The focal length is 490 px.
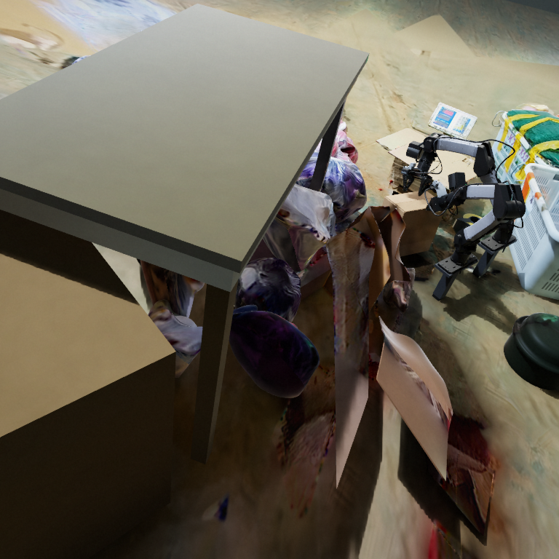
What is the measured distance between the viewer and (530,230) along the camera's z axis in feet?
7.83

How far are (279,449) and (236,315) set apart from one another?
45.4 centimetres

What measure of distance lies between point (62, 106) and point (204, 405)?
81.6cm

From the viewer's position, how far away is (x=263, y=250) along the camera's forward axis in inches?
82.63

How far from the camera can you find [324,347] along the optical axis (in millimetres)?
1895

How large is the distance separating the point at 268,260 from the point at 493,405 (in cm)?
100.1

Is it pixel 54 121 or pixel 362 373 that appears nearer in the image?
pixel 54 121

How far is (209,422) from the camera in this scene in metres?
1.32

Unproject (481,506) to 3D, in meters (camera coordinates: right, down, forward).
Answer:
(0.621, 0.699, 1.501)

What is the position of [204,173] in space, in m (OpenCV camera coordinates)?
(-0.163, -0.232, 1.068)

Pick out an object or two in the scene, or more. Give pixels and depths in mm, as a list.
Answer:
- green bag [546,123]: 2717 mm
- dark purple bag [277,349]: 1476 mm
- digital weighing scale [444,122]: 2807 mm

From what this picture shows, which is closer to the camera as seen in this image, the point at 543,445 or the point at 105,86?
the point at 105,86

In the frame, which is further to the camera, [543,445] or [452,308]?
[452,308]

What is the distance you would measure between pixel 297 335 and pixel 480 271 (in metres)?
1.25

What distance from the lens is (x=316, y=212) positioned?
6.632ft

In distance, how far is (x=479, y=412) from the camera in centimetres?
179.7

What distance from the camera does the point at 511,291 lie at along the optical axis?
234.3 cm

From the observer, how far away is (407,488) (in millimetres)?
1537
